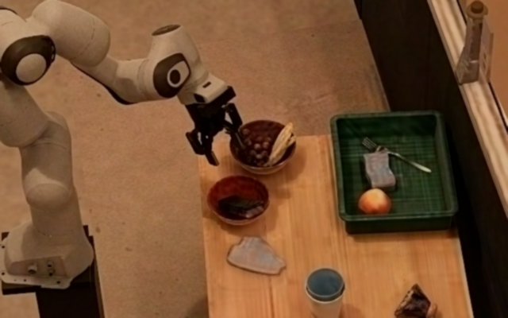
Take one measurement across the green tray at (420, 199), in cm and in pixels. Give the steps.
Physical size ≈ 27.5 cm
Opposite edges: (335, 175), (452, 168)
Size in pixels = sqrt((452 - 335)^2 + (175 - 168)^2) = 117 px
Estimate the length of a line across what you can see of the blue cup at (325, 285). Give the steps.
Physical size ≈ 8.3 cm
Opposite edges: (306, 285), (343, 285)
Size in pixels = 343 - 306 = 37 px
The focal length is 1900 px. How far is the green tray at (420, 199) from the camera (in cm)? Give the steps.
Distance from the camera = focal length * physical size / size in pixels = 1900 * 27.5 / 117 = 446.6 cm
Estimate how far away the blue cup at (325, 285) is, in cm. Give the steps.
Distance from the camera = focal length * physical size / size in pixels = 1900 * 8.3 / 37 = 426.2 cm
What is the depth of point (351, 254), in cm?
440.8
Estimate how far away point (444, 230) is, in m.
4.440
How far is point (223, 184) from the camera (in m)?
4.505
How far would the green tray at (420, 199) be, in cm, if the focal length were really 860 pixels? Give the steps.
Distance from the camera = focal length * physical size / size in pixels = 860 * 27.5 / 117 = 202.1 cm
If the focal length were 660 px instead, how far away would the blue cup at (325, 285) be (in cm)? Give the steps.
Distance from the camera = focal length * physical size / size in pixels = 660 * 8.3 / 37 = 148.1 cm
